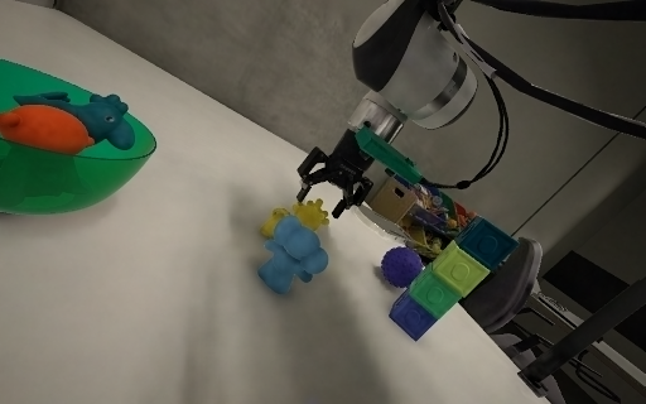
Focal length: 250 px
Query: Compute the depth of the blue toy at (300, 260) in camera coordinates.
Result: approx. 0.290m
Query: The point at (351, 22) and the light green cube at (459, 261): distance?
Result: approx. 1.145m
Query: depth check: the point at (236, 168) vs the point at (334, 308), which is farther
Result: the point at (236, 168)
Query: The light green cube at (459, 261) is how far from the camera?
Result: approx. 0.360m
